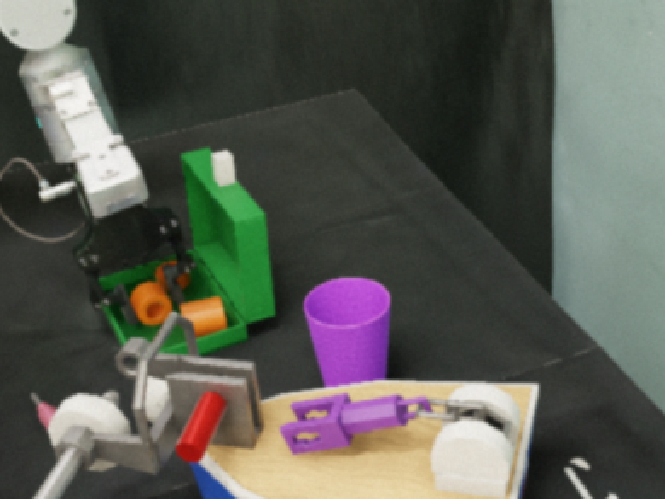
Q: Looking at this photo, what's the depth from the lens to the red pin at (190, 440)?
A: 66 centimetres
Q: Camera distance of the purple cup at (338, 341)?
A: 82 centimetres
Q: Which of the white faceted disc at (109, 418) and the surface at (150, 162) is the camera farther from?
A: The surface at (150, 162)
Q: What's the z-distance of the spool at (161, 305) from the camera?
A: 98 centimetres
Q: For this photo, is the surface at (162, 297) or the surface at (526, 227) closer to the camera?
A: The surface at (162, 297)
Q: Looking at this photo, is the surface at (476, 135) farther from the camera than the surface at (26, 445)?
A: Yes
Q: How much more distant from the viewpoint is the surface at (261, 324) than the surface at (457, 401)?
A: 30 centimetres
